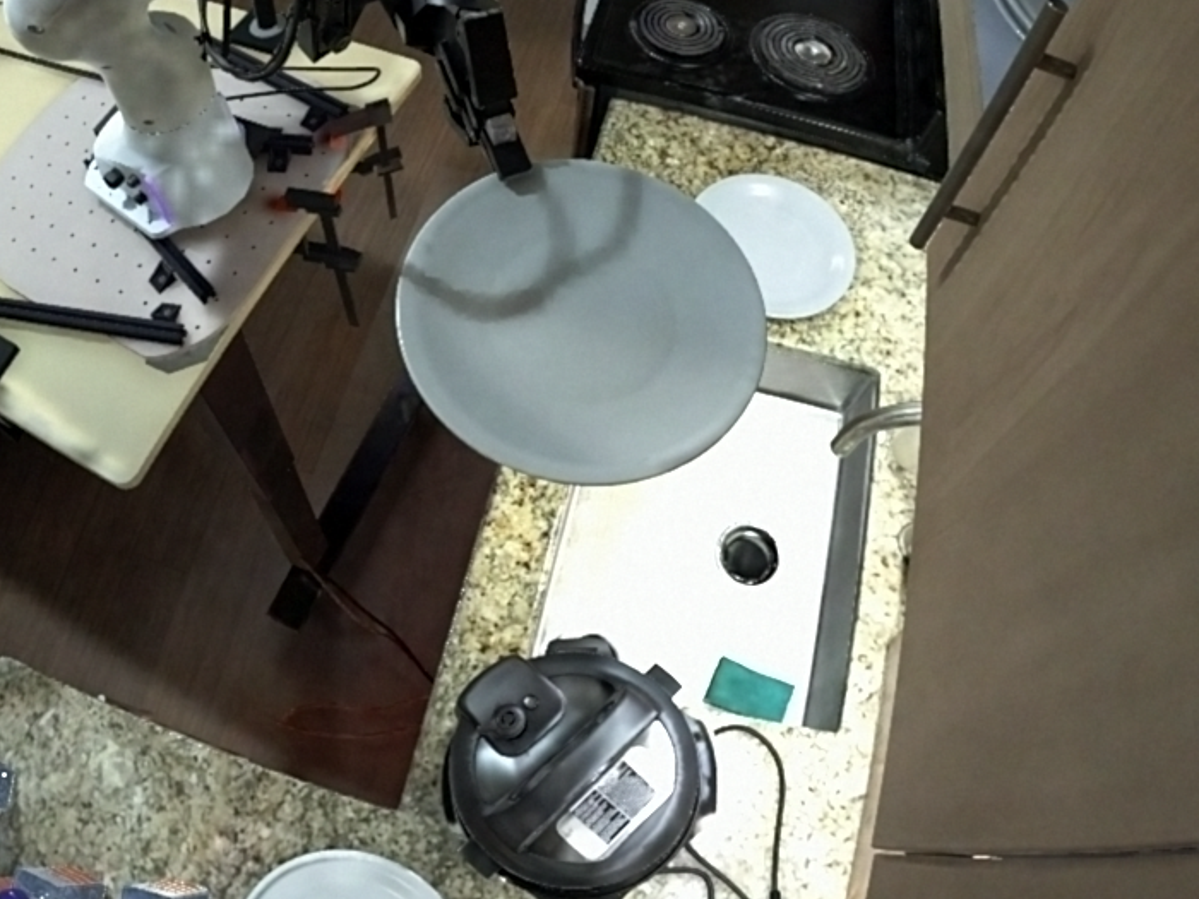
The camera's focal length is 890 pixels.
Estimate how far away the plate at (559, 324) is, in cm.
53.9
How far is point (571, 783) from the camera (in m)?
0.67
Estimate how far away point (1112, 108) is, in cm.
34.9
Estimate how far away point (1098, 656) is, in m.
0.27
